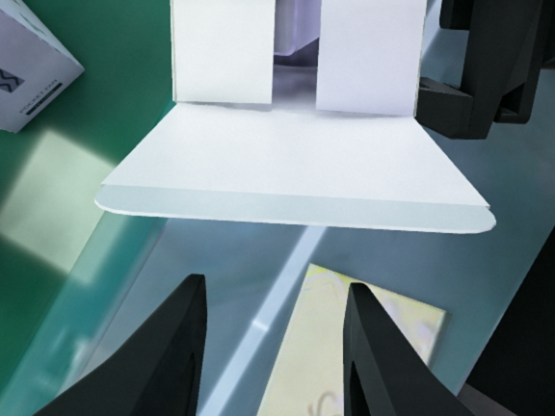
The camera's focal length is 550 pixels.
From the lens, the surface at (390, 291) is about forty-one centimetres away.
Comparing the surface at (154, 252) with the white carton at (356, 128), the nearer to the camera is the white carton at (356, 128).
Seen from the camera, the surface at (314, 233) lies at a depth of forty-one centimetres.
The camera is separated from the surface at (81, 173) by forty-two centimetres.
